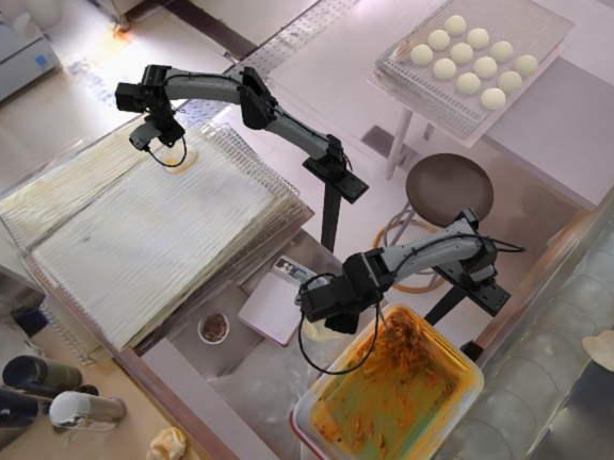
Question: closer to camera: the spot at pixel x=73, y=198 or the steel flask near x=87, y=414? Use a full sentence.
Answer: From the camera's viewpoint, the closer of the spot at pixel x=73, y=198 and the steel flask near x=87, y=414 is the steel flask near x=87, y=414.

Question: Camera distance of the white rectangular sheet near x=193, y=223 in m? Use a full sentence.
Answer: Looking through the camera, the white rectangular sheet near x=193, y=223 is about 1.180 metres away.

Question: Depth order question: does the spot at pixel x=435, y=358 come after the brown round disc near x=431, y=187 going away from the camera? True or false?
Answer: false

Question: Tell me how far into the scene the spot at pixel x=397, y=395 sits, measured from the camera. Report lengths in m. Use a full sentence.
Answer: Along the camera's viewing axis, the spot at pixel x=397, y=395 is 1.078 metres out.

